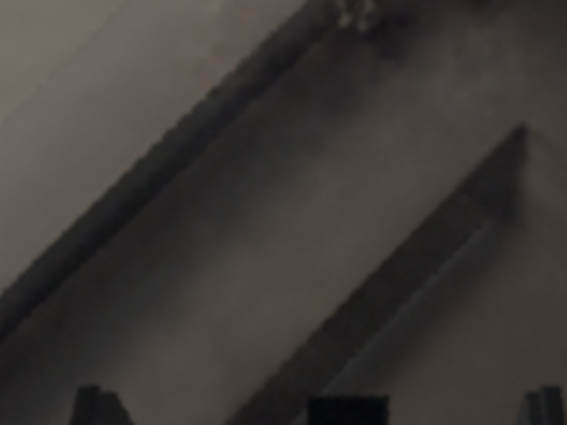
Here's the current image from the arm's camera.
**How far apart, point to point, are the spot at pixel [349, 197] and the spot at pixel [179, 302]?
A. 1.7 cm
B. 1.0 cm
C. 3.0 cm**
C

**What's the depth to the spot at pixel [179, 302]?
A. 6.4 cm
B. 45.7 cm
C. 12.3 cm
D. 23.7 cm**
C

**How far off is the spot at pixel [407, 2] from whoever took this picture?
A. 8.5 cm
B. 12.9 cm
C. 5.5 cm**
B

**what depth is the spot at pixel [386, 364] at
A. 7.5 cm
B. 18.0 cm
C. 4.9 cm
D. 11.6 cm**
D

